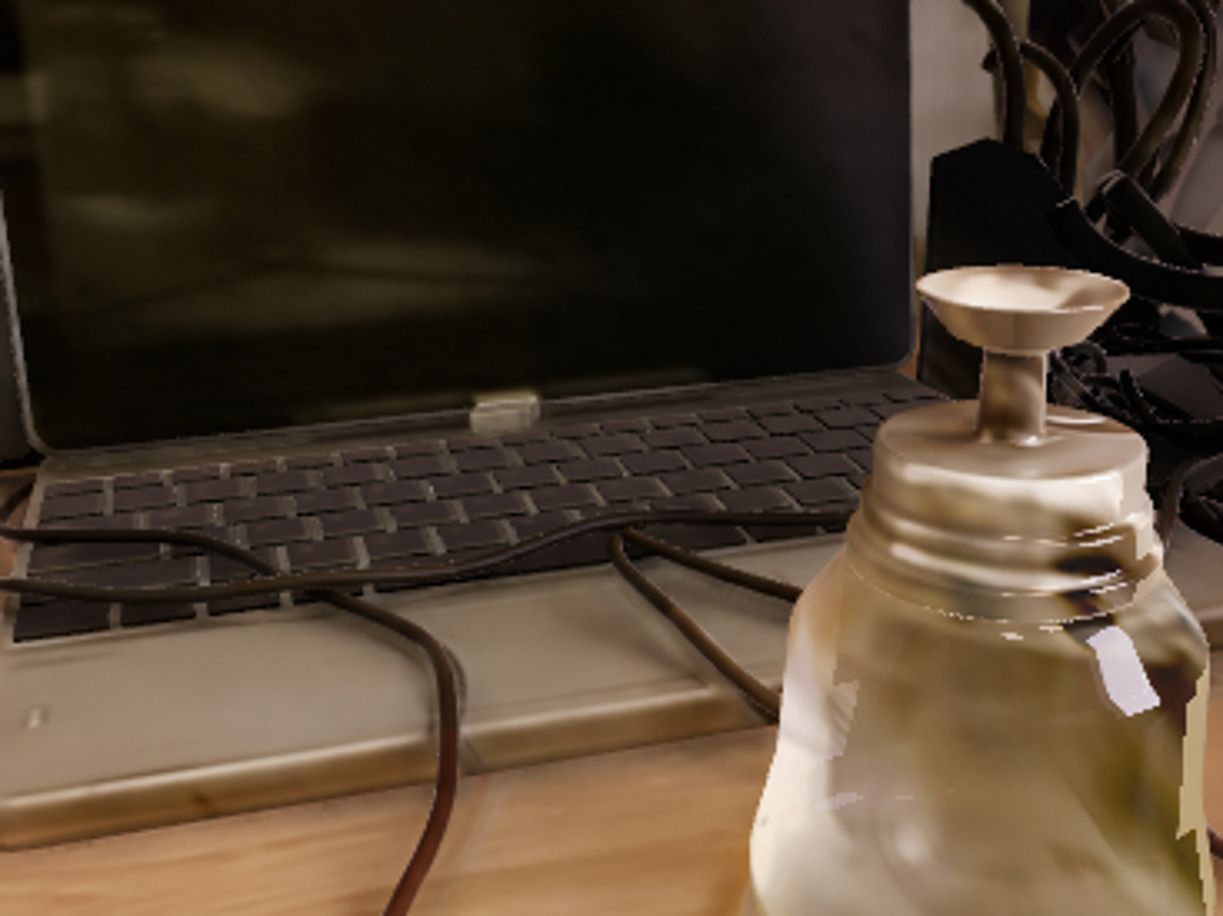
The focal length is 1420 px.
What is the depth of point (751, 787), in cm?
27.2
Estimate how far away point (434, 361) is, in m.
0.433
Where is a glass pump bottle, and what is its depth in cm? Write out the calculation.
Location: (1074, 797)
Opposite edges: (767, 783), (1205, 816)
Size in the image = √((1205 - 767)² + (816 - 783)²) = 439 px
True size ≈ 6.2 cm
Distance = focal length · true size / size in the image = 1420 · 6.2 / 439 = 20.1 cm
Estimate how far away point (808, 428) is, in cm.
42.7
